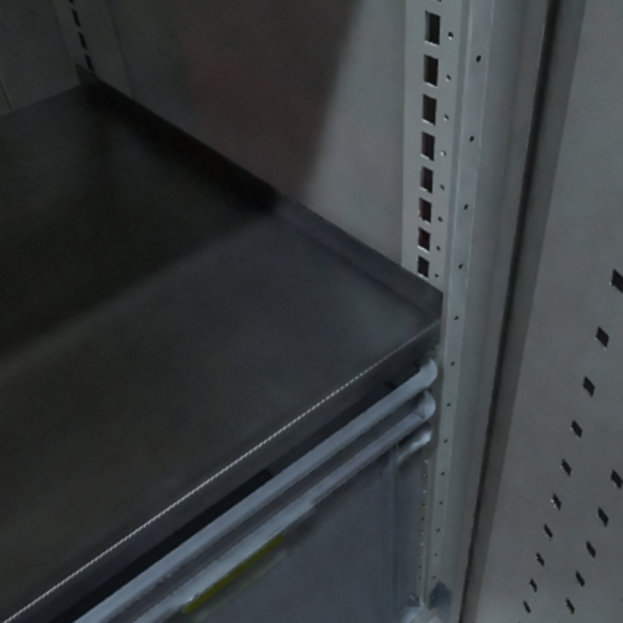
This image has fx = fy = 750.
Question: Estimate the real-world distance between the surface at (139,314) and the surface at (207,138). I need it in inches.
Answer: 11.1

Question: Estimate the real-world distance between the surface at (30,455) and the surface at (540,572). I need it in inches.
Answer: 14.8

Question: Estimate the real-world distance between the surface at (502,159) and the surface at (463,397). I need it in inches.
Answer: 9.1

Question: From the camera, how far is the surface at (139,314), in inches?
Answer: 23.2

